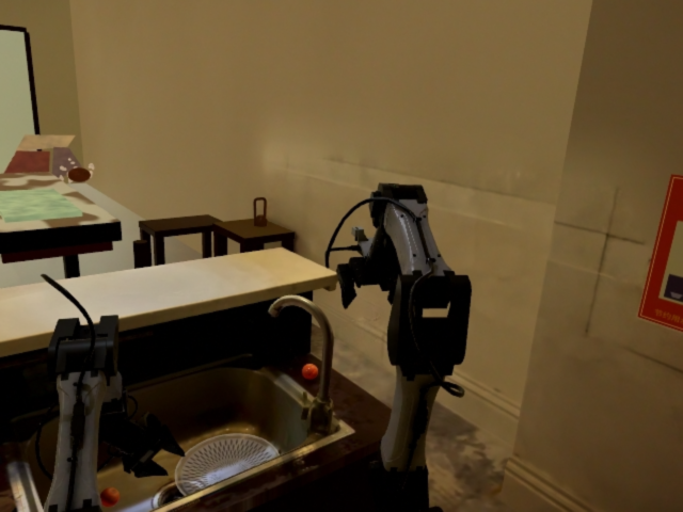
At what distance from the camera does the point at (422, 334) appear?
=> 66.6 cm
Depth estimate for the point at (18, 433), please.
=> 105.7 cm
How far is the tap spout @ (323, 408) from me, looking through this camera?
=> 106.8 cm
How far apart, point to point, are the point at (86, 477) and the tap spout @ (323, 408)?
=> 48.4 cm
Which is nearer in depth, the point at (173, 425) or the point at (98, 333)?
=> The point at (98, 333)
